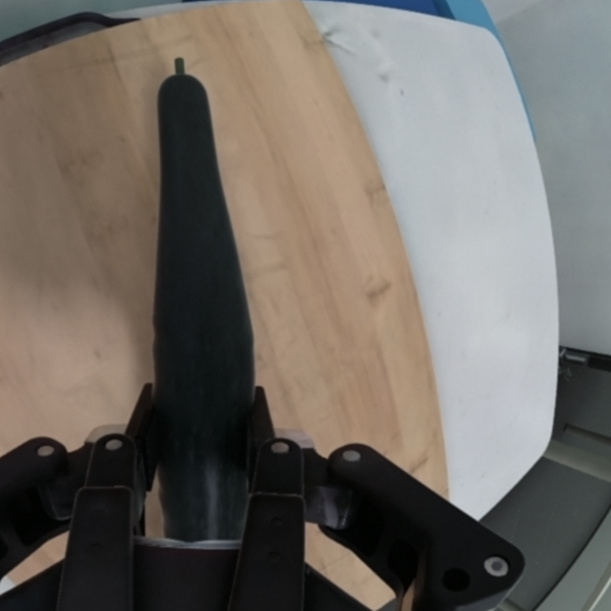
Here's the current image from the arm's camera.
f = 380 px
What is the depth value of the spot at pixel x=275, y=373?
A) 223 millimetres
B) 395 millimetres
A
I want to know how far the spot at pixel x=502, y=493 is from the camera.
A) 895 millimetres
B) 441 millimetres
B
What depth would a depth sensor at the camera report for the dark green cucumber at pixel x=196, y=460?
A) 74 millimetres
B) 107 millimetres
C) 51 millimetres
D) 35 millimetres
B
Looking at this photo, what's the depth of the spot at pixel x=398, y=75?
A) 154 millimetres
B) 486 millimetres
C) 87 millimetres
D) 274 millimetres
D
the depth at the spot at pixel x=446, y=26?
A) 662 millimetres
B) 140 millimetres
C) 305 millimetres
D) 65 millimetres
C
Is distance camera to the spot at pixel x=350, y=199 smaller than 400 millimetres?
A) No
B) Yes
B
